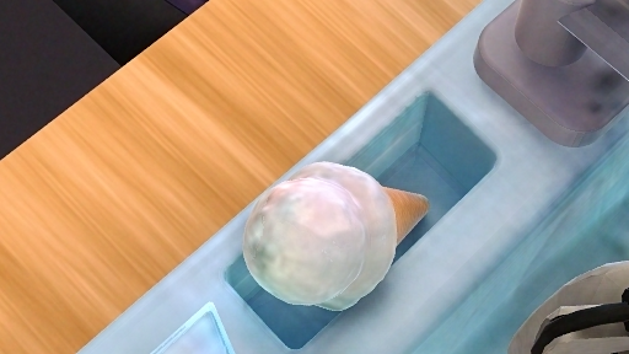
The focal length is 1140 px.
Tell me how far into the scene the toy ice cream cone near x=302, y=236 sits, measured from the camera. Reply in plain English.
The distance between the lens and the toy ice cream cone near x=302, y=236 is 31.3 centimetres.
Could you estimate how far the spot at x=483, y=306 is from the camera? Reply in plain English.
From the viewpoint of this photo, the spot at x=483, y=306 is 37.5 centimetres away.
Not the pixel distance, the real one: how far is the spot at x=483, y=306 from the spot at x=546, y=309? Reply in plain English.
The actual distance between the spot at x=483, y=306 and the spot at x=546, y=309 is close to 10.1 centimetres.
